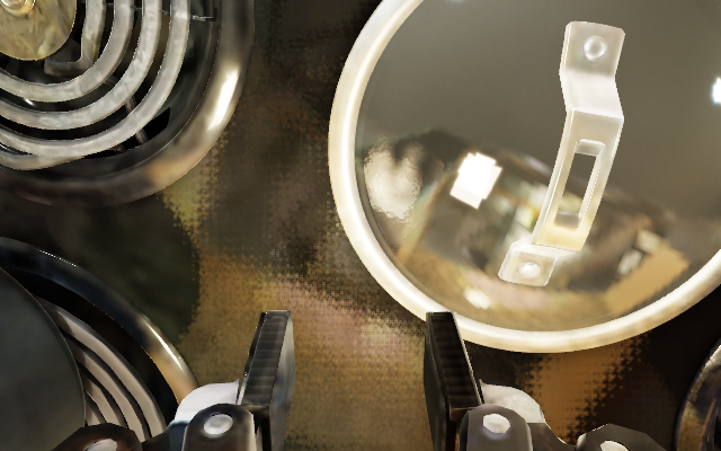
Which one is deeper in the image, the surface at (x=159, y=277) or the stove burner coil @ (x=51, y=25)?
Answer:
the surface at (x=159, y=277)
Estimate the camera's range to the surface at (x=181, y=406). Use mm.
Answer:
106mm
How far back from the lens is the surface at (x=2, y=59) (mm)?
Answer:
235mm
